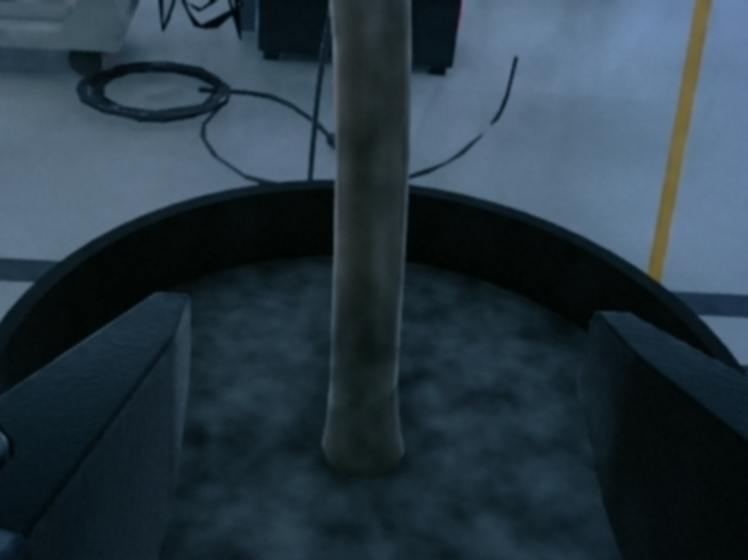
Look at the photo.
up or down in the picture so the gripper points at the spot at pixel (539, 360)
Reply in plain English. Go down to aim at the spot at pixel (539, 360).
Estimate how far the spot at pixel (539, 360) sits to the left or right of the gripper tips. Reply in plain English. 3.0 centimeters right, approximately.
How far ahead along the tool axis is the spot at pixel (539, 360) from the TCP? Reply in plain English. That'd be 4.6 centimeters.
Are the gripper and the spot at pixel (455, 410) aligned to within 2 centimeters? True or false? False
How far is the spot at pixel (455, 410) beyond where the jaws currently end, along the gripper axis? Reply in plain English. 3.3 centimeters from the fingertips.
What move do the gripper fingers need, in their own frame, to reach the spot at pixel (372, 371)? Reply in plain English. Approximately 0.0 centimeters left, 1.3 centimeters down and 1.6 centimeters forward.
